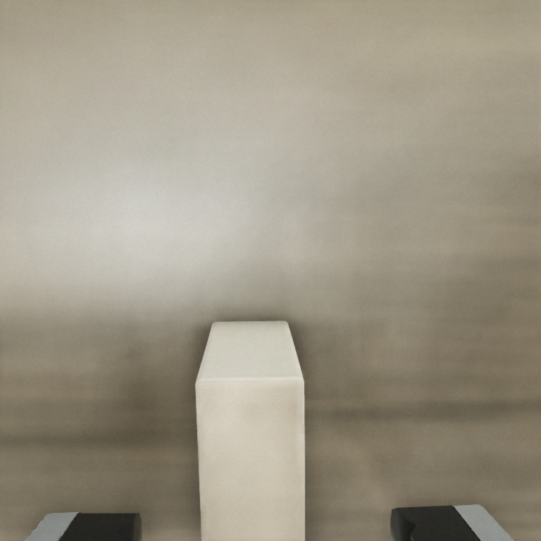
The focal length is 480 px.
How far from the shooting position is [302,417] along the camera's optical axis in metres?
0.063

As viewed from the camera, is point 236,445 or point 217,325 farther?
point 217,325

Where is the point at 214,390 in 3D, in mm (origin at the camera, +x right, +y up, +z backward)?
(-7, -16, -62)

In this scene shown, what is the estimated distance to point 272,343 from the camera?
77 mm

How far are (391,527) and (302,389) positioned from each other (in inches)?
1.50

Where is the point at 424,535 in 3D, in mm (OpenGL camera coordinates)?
(23, -39, -71)

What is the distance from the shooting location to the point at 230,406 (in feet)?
0.205

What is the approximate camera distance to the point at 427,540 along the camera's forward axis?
0.070 meters

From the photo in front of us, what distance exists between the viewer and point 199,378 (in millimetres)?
63

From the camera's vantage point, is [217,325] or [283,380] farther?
[217,325]

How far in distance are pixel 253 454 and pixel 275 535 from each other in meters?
0.013

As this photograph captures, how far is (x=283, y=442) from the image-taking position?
6.4cm

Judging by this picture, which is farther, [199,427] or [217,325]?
[217,325]

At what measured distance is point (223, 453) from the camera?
0.209ft

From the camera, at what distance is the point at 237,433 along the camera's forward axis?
0.063 metres

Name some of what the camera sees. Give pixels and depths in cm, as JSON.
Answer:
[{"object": "wooden block", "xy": [234, 430], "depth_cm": 6.3}]

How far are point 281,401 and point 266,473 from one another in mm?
10

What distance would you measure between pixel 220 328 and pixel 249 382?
24 millimetres
